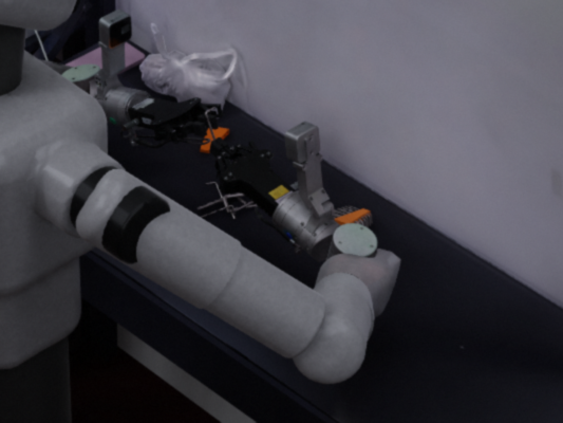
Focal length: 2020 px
**Question:** Could you estimate how far the white plastic bag seen at (187, 79) is from the camera? (in meters)
**Answer:** Approx. 3.12 metres

**Question:** From where the camera is, is the spot at pixel (255, 198) the more distant one compared to the spot at pixel (190, 265)? Reply YES or NO.
**Answer:** YES

**Question:** Which object, the spot at pixel (179, 195) or the spot at pixel (86, 231), has more distance to the camera?
**Answer:** The spot at pixel (179, 195)

**Question:** Compute the depth of the spot at pixel (288, 283) in camera coordinates. (in meters)
**Answer:** Approx. 2.31 metres

**Question:** Judging from the image, how far is the spot at pixel (77, 97) from the white plastic bag seen at (187, 79)? (in meters)
**Answer:** Approx. 0.79 metres

**Question:** how far the spot at pixel (179, 195) from the spot at pixel (255, 198)
(in meters)
**Answer:** Approx. 0.29 metres

